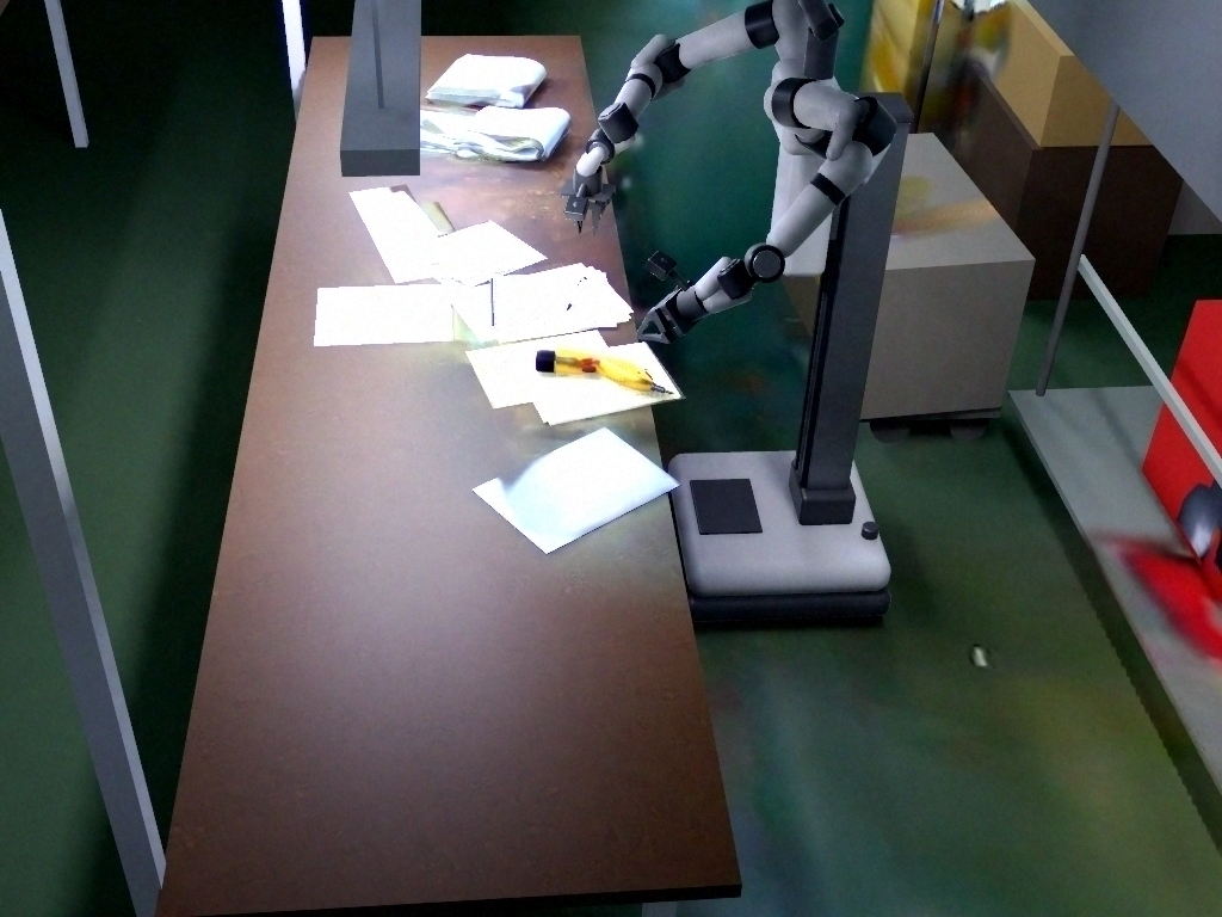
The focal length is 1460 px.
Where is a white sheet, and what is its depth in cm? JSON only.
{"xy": [343, 326], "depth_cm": 289.9}
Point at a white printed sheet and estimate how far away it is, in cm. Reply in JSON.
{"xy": [545, 300], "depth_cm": 298.7}
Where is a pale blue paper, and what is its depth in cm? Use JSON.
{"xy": [587, 480], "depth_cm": 253.5}
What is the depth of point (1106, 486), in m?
3.62
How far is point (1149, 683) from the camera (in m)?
3.34
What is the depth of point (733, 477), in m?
3.58
